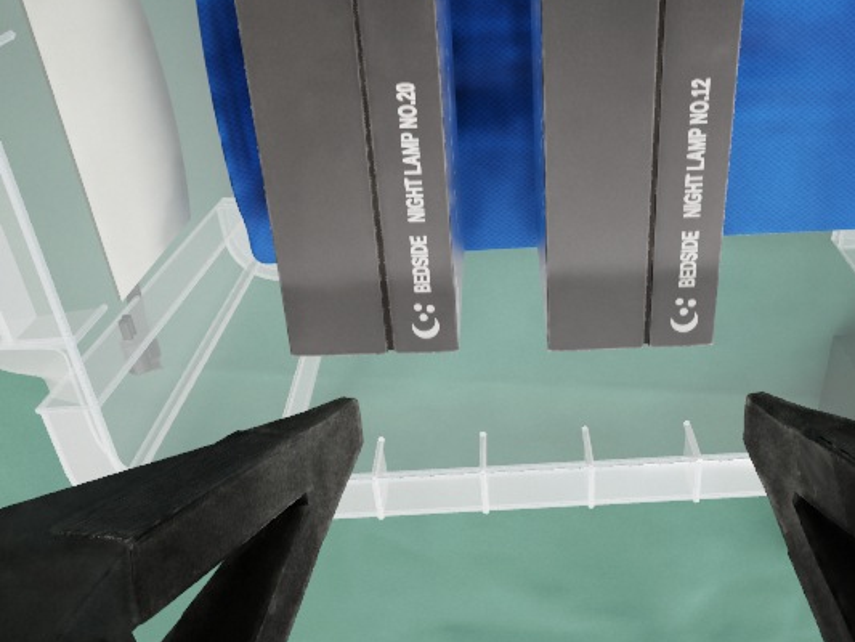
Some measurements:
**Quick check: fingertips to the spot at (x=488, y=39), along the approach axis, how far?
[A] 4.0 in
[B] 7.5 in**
[B]

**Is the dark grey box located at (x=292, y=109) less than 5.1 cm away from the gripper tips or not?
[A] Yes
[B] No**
[B]

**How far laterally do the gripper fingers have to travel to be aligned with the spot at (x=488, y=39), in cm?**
Left: 1.9 cm

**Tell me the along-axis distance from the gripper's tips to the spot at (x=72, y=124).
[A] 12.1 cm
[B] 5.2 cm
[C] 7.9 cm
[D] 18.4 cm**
[C]

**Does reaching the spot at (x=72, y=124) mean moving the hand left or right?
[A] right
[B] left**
[B]

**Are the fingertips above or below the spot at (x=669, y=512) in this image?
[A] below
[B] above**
[B]

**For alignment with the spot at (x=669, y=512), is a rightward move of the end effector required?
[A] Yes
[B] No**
[A]

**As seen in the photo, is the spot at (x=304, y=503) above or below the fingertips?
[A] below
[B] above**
[A]

